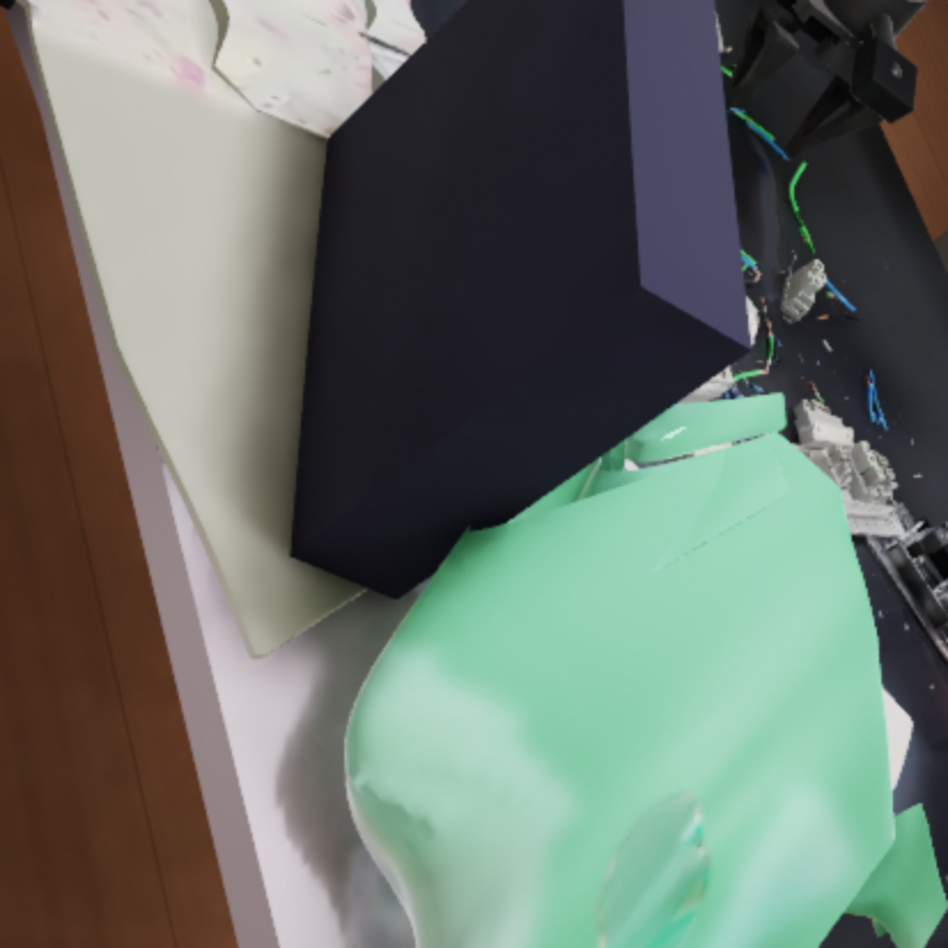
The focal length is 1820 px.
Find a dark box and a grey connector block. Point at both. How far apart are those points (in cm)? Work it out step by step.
Dark box: pixel (584, 203), depth ≈ 82.1 cm
Grey connector block: pixel (793, 297), depth ≈ 135.7 cm
Offset across the image ≈ 14.4 cm
Depth offset = 135.7 − 82.1 = 53.6 cm
Straight-line distance = √(offset across the image² + depth offset²) = √(14.4² + 53.6²) = 55.5 cm
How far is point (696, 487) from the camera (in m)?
0.901
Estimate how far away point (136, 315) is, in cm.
92.1
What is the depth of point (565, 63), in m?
0.890
